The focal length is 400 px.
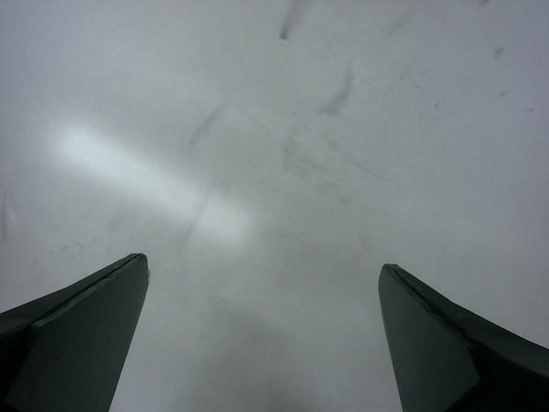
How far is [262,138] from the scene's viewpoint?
25.4cm

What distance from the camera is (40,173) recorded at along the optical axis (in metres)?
0.250

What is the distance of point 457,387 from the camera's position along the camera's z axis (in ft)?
0.287

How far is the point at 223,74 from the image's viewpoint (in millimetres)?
262

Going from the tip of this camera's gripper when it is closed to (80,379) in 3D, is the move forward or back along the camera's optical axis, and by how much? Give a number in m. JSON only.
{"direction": "back", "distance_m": 0.040}

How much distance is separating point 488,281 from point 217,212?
16.8cm

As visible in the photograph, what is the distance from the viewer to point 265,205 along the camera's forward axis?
0.245 meters

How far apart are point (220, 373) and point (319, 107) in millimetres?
174

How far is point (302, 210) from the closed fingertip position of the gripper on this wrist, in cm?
10.6

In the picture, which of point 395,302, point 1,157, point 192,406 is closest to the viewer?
point 395,302

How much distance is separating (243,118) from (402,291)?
0.169m

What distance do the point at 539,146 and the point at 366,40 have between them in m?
0.130

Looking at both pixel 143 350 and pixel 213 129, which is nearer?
pixel 143 350

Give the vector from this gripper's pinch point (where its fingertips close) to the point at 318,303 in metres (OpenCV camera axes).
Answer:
(0.031, 0.040, 0.092)

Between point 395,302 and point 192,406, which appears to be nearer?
point 395,302

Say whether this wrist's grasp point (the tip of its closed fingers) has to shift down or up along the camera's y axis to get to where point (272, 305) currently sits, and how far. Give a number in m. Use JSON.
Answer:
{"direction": "down", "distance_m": 0.042}

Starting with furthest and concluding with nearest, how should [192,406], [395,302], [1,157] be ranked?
[1,157] > [192,406] > [395,302]

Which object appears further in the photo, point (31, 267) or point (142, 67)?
point (142, 67)

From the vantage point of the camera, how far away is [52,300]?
0.097m

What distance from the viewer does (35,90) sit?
261 mm

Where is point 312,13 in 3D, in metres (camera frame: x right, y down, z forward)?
(0.026, -0.131, 0.270)

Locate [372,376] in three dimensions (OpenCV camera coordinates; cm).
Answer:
(5.6, 9.7, 22.6)

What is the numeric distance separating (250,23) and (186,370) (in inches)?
8.83

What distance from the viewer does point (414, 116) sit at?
0.839ft

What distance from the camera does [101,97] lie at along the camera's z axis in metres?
0.259

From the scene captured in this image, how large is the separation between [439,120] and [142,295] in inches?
8.22

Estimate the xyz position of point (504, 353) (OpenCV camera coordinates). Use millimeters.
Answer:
(44, 28, 76)
